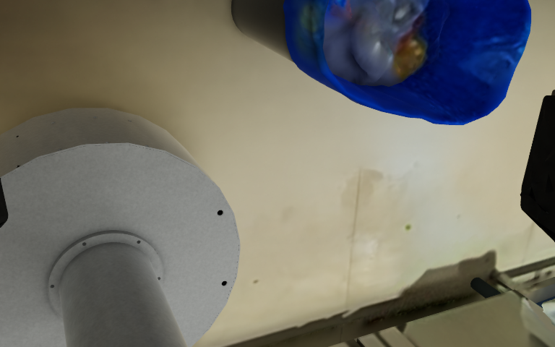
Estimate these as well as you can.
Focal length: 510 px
The spot at pixel (x=307, y=11) has a depth from the camera of 27.2 in.
The spot at pixel (x=257, y=2) has a depth from the camera of 36.7 in.
The spot at pixel (x=209, y=230) has a depth from the camera of 37.5 in.
The spot at pixel (x=107, y=308) has a depth from the camera of 27.7 in.
